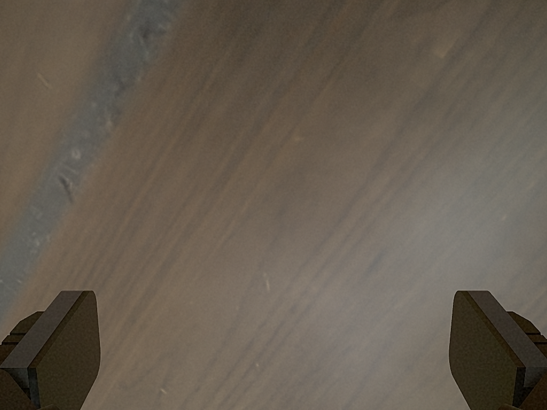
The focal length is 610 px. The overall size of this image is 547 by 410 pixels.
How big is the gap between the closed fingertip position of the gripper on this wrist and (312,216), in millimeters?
109

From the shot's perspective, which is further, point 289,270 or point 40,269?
point 40,269

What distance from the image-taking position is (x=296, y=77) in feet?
0.795

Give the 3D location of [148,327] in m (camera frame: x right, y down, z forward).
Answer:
(-0.060, 0.059, 0.293)

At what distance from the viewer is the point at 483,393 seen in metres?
0.125

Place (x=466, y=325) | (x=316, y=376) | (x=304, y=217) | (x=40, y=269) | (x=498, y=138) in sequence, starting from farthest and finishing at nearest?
(x=40, y=269), (x=316, y=376), (x=304, y=217), (x=498, y=138), (x=466, y=325)

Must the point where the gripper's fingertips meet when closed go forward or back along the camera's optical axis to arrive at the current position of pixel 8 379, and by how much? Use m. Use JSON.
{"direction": "back", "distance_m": 0.050}

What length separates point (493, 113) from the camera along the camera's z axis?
0.228 meters

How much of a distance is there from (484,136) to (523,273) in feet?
0.190

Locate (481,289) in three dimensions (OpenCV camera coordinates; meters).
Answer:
(0.085, 0.034, 0.248)

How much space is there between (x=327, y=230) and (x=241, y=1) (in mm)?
100

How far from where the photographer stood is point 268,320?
0.276 metres

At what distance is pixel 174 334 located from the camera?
0.290m

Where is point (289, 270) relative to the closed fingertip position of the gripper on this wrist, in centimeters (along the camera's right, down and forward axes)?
(0.7, 0.1, 11.5)

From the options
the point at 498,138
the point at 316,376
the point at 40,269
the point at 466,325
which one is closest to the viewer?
the point at 466,325

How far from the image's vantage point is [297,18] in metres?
0.236

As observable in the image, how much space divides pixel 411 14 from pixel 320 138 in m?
0.059

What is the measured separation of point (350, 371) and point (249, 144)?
4.40 inches

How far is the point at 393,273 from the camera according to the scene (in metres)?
0.255

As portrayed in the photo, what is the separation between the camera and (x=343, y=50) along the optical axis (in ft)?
0.771

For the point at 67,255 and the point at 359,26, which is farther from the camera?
the point at 67,255

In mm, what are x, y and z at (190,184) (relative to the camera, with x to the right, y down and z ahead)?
(-36, -9, 266)

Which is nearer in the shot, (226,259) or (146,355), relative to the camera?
(226,259)

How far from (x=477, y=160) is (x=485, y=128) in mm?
13

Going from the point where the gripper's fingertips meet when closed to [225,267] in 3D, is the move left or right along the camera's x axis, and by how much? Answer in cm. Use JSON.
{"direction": "left", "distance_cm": 2.2}

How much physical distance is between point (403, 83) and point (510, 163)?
0.167ft

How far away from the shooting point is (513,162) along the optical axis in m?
0.231
